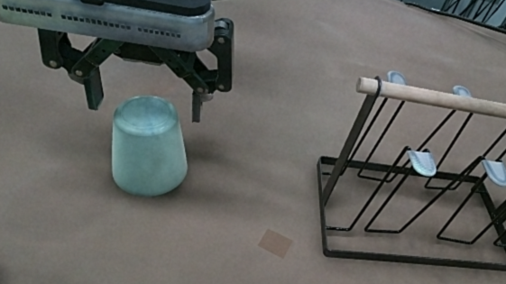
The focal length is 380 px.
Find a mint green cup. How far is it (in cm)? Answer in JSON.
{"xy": [150, 139], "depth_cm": 35.6}
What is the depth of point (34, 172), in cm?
39.0
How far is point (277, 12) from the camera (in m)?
0.749
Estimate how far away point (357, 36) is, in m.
0.754
